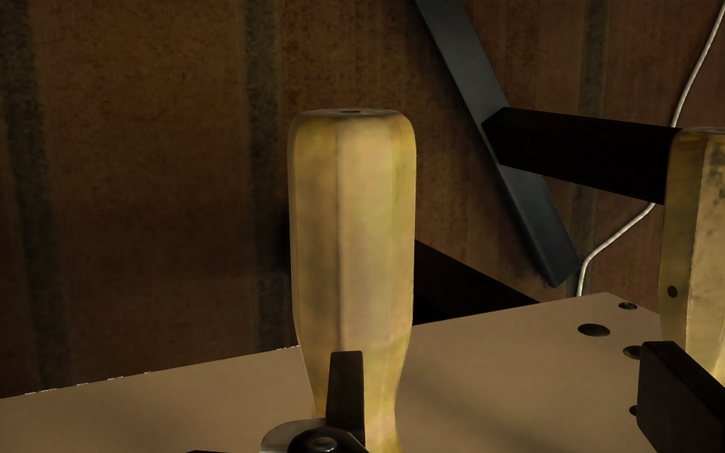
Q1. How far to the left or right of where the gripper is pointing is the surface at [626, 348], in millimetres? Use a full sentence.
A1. With respect to the gripper tips, the lateral displacement of the surface at [626, 348] is 154 mm to the right.

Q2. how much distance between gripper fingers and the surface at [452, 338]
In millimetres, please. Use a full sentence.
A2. Distance from the claw tips to the surface at [452, 338] is estimated at 344 mm.

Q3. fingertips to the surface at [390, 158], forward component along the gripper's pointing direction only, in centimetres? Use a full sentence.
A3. Looking down the gripper's axis, the fingertips are behind the surface at [390, 158] by 3.1 cm.

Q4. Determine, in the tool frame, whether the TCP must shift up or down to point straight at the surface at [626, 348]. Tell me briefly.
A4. Move down.

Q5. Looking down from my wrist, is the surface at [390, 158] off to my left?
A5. Yes

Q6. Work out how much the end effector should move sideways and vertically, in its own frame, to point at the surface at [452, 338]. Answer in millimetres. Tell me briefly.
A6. Move 37 mm to the right and 129 mm down.

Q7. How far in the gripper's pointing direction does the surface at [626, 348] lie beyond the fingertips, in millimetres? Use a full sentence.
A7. The fingertips would draw level with the surface at [626, 348] after a forward move of 293 mm.

